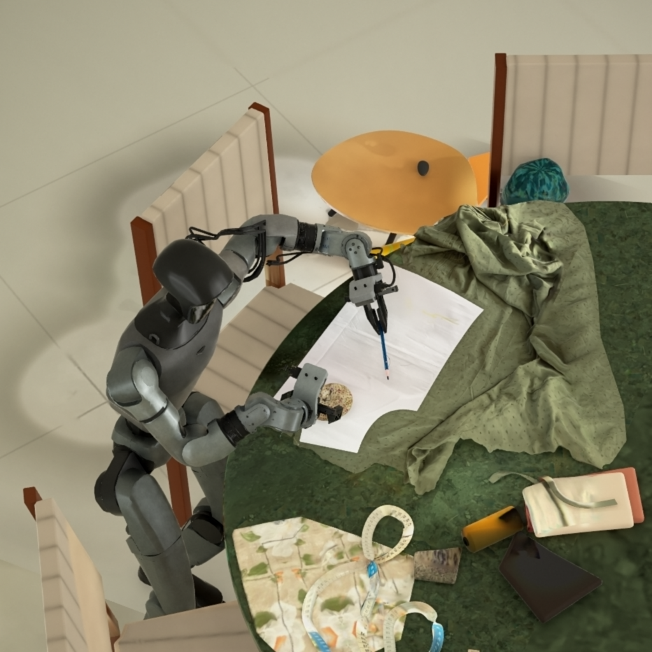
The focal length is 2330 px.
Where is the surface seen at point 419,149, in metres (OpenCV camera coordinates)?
(0.238, -0.447, 5.905)

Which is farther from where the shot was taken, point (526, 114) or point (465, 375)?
point (526, 114)

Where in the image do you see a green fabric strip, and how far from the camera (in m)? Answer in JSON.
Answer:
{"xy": [552, 483], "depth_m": 4.352}

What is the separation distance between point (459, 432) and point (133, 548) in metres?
0.69

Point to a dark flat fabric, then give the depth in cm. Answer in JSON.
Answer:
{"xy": [553, 587], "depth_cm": 422.4}

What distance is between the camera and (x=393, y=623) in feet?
13.80

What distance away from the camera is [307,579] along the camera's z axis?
4274 mm

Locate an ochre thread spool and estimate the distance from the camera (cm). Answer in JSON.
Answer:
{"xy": [517, 520], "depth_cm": 430.6}

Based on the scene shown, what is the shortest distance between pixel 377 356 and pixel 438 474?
323 millimetres

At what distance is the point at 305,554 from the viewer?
14.148 feet

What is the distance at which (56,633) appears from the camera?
4.00 m

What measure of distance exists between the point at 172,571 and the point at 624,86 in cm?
141.2

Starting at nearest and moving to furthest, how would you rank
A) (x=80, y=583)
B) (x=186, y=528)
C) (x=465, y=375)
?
1. (x=80, y=583)
2. (x=465, y=375)
3. (x=186, y=528)

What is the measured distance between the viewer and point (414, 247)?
4814 mm

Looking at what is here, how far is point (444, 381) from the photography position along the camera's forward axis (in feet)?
15.04

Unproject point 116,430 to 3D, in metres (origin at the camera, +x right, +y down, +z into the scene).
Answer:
(-0.411, 0.206, 4.572)

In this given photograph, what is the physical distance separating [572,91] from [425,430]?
90.4 centimetres

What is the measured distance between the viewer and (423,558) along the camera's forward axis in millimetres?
4289

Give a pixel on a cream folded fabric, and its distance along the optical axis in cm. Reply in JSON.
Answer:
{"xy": [609, 486], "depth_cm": 435.9}

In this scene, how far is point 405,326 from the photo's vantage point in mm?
4678

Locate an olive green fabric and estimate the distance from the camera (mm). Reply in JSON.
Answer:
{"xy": [536, 268], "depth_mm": 4744}

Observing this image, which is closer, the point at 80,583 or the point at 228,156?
the point at 80,583
